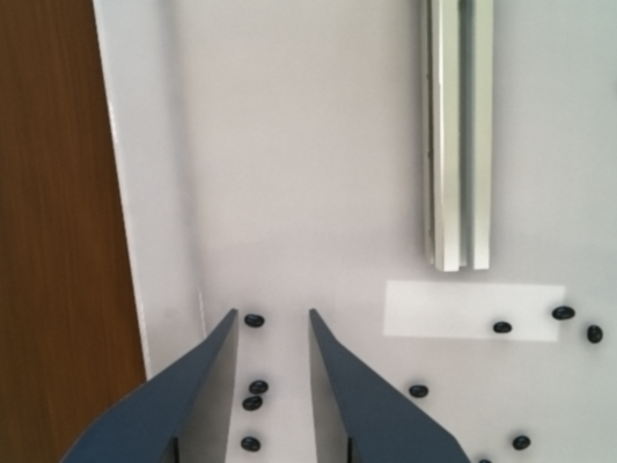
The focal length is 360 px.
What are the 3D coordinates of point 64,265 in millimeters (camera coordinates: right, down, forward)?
(-118, 16, 167)

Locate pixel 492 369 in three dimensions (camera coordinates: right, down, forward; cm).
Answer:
(8.8, 6.7, 18.3)

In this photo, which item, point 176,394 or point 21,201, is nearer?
point 176,394

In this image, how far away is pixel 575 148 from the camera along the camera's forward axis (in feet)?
0.551

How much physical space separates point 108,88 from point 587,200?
205 mm

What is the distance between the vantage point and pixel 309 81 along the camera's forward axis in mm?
158

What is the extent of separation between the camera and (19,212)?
16.3cm

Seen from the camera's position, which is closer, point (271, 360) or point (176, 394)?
point (176, 394)

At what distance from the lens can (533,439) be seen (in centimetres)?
19.0

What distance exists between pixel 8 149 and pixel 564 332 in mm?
273

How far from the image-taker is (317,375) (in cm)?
11.4

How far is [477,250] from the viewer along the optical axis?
152mm

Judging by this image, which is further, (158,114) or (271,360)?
(271,360)

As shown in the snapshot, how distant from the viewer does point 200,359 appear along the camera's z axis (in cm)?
10.1

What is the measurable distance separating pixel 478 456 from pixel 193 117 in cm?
21.5

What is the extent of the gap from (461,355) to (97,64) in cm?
21.5

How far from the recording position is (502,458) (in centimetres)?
19.1
